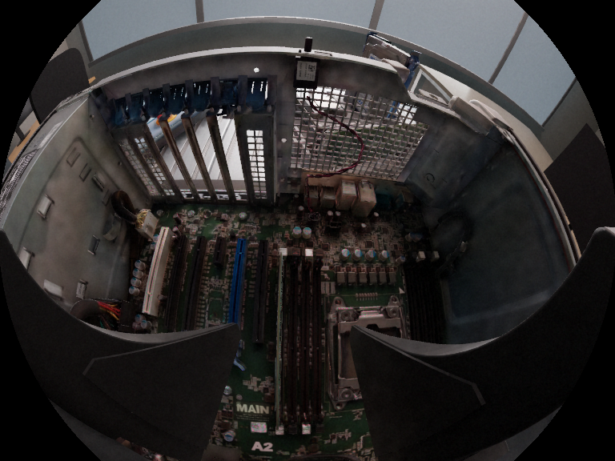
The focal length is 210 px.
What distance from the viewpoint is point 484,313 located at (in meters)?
0.132

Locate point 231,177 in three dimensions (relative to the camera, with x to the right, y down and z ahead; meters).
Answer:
(-0.098, -0.069, 0.259)

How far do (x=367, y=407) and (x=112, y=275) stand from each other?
222mm

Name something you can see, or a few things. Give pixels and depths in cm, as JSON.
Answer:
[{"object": "green ram module", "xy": [277, 369], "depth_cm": 12.0}]

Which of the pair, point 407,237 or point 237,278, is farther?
point 407,237

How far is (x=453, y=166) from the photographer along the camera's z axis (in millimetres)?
150

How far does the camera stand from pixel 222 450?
101 mm

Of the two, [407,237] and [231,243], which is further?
[407,237]

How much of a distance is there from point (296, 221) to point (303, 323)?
3.91 inches

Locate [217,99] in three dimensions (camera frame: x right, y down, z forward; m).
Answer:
(-0.064, -0.093, 0.122)

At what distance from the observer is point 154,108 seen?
11.3 cm

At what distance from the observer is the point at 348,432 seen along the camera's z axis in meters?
0.123

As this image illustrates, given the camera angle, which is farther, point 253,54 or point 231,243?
point 231,243

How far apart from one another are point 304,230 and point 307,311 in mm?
74

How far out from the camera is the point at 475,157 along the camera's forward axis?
0.132 m

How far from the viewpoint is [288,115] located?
144 mm

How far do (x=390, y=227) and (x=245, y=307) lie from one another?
0.169 meters

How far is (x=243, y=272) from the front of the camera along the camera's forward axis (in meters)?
0.176
